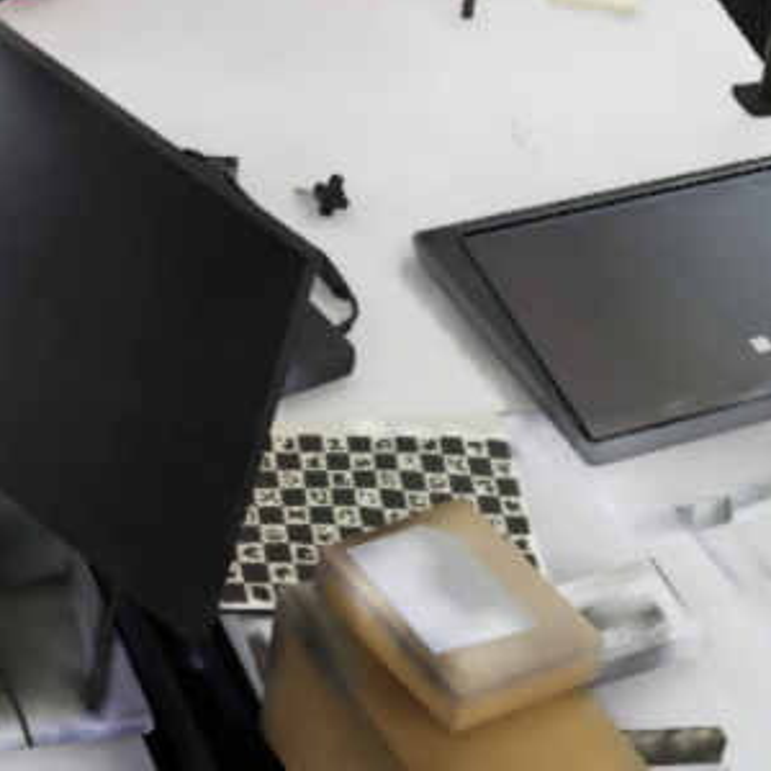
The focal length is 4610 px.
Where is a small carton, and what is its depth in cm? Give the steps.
Location: (422, 579)
Edge pixels: (372, 529), (542, 698)
Span in the image = sqrt((542 - 372)^2 + (698 - 529)^2) = 240 px
Physical span: about 17.8 cm
Distance from the camera = focal length * physical span / span in the image = 4610 * 17.8 / 240 = 341.9 cm
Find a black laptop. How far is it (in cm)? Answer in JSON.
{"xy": [759, 294], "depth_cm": 383.4}
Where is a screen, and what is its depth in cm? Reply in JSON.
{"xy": [165, 335], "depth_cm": 307.1}
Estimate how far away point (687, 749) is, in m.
3.379
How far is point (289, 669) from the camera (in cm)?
329.2
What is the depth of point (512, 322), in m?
3.763
